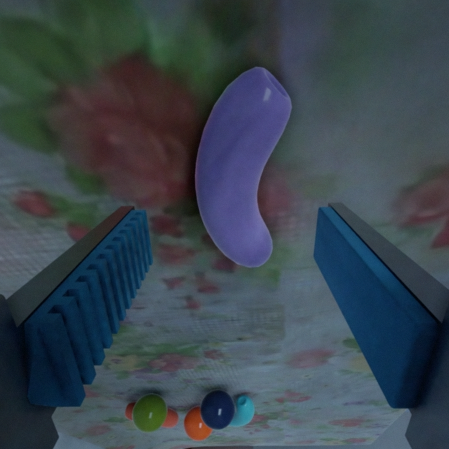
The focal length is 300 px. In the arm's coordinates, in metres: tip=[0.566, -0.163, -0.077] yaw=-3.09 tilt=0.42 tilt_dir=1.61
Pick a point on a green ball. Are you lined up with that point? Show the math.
Green ball: pixel (154, 411)
Going straight down, the gripper lands at: (231, 218)
Gap right in the picture ≈ -0.077 m
Gap up in the picture ≈ -0.250 m
Picture right, in the arm's axes = (cos(yaw), sin(yaw)) = (cos(-3.09), sin(-3.09)) = (-0.999, -0.052)
Picture up, in the arm's axes = (-sin(yaw), cos(yaw)) = (0.052, -0.999)
Move = gap right × picture right + gap up × picture up = -0.077 × (-0.999, -0.052) + (-0.250) × (0.052, -0.999) = (0.064, 0.254) m
Goal = tip + move = (0.566, -0.163) + (0.064, 0.254) = (0.630, 0.091) m
Distance to move = √(0.064² + 0.254²) = 0.262 m
Lined up (within 0.02 m)? 0.262 ≥ 0.02, so no
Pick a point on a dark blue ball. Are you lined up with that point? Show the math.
Dark blue ball: pixel (219, 405)
Going straight down, the gripper lands at: (231, 218)
Gap right in the picture ≈ -0.015 m
Gap up in the picture ≈ -0.238 m
Picture right, in the arm's axes = (cos(yaw), sin(yaw)) = (cos(-3.09), sin(-3.09)) = (-0.999, -0.052)
Picture up, in the arm's axes = (-sin(yaw), cos(yaw)) = (0.052, -0.999)
Move = gap right × picture right + gap up × picture up = -0.015 × (-0.999, -0.052) + (-0.238) × (0.052, -0.999) = (0.003, 0.239) m
Goal = tip + move = (0.566, -0.163) + (0.003, 0.239) = (0.569, 0.076) m
Distance to move = √(0.003² + 0.239²) = 0.239 m
Lined up (within 0.02 m)? 0.239 ≥ 0.02, so no
